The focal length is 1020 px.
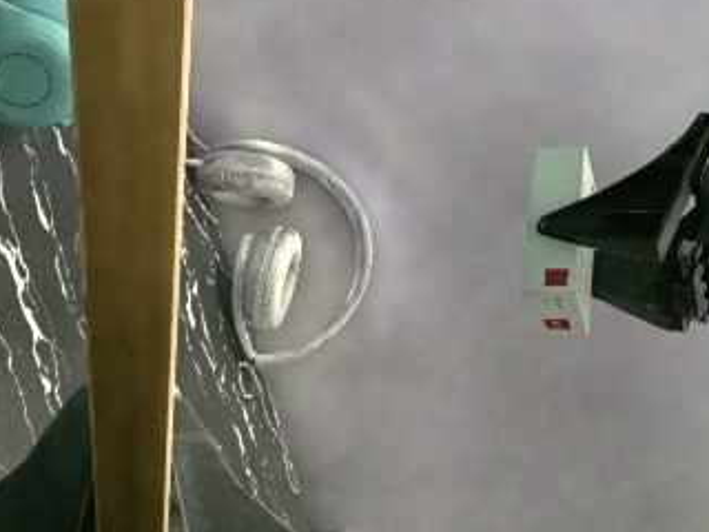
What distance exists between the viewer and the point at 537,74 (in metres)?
0.897

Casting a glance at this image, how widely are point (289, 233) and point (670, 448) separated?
0.361m

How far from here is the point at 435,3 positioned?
2.987ft

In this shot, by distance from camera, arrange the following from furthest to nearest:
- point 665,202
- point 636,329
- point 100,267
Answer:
point 636,329 > point 665,202 > point 100,267

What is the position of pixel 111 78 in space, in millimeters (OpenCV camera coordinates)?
(-11, -9, 45)

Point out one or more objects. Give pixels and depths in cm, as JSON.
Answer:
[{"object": "white headphones", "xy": [269, 298], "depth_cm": 86.9}, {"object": "small white cardboard box", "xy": [555, 176], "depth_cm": 71.0}]

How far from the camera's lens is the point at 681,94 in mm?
876

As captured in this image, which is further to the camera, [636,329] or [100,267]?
[636,329]

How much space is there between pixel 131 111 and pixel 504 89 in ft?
2.887

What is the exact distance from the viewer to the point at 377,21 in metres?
0.922

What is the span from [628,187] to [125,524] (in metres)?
0.635

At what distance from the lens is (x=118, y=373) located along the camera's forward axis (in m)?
0.063

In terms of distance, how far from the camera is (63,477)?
98mm

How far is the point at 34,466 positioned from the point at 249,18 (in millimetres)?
887

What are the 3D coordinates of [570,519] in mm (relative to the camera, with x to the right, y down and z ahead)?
(180, 217, 950)

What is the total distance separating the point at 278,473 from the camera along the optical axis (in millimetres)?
911

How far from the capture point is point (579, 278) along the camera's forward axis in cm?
67.9

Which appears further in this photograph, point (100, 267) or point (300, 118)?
point (300, 118)
